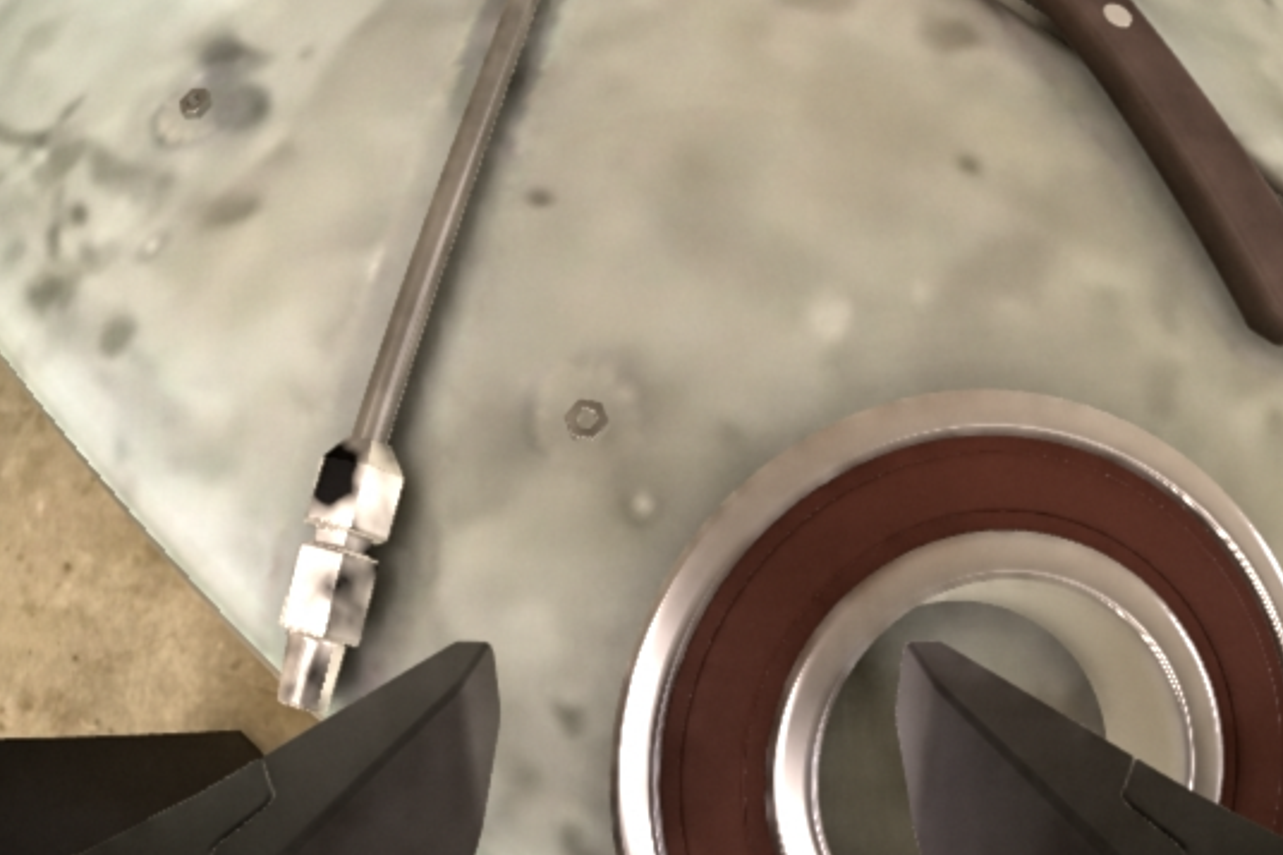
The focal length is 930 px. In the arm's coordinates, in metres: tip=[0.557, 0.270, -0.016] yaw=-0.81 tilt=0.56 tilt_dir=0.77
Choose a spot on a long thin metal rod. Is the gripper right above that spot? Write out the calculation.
Long thin metal rod: pixel (362, 504)
Where the gripper would land: (698, 687)
Gap right in the image ≈ -0.049 m
Gap up in the image ≈ 0.026 m
Image right, in the arm's axes = (cos(yaw), sin(yaw)) = (cos(-0.81), sin(-0.81)) = (0.689, -0.724)
Image up, in the arm's axes = (-sin(yaw), cos(yaw)) = (0.724, 0.689)
Move = gap right × image right + gap up × image up = -0.049 × (0.689, -0.724) + 0.026 × (0.724, 0.689) = (-0.015, 0.053) m
New position = tip + move = (0.557, 0.270) + (-0.015, 0.053) = (0.542, 0.323) m
Length of the move = √((-0.015)² + 0.053²) = 0.055 m
Lined up (within 0.02 m)? 0.055 ≥ 0.02, so no
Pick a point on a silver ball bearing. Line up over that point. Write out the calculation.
Silver ball bearing: pixel (1181, 621)
Where the gripper would land: (698, 687)
Gap right in the image ≈ 0.066 m
Gap up in the image ≈ 0.008 m
Image right, in the arm's axes = (cos(yaw), sin(yaw)) = (cos(-0.81), sin(-0.81)) = (0.689, -0.724)
Image up, in the arm's axes = (-sin(yaw), cos(yaw)) = (0.724, 0.689)
Move = gap right × image right + gap up × image up = 0.066 × (0.689, -0.724) + 0.008 × (0.724, 0.689) = (0.051, -0.042) m
New position = tip + move = (0.557, 0.270) + (0.051, -0.042) = (0.608, 0.228) m
Length of the move = √(0.051² + (-0.042)²) = 0.066 m
Lined up before the move (within 0.02 m)? 0.066 ≥ 0.02, so no
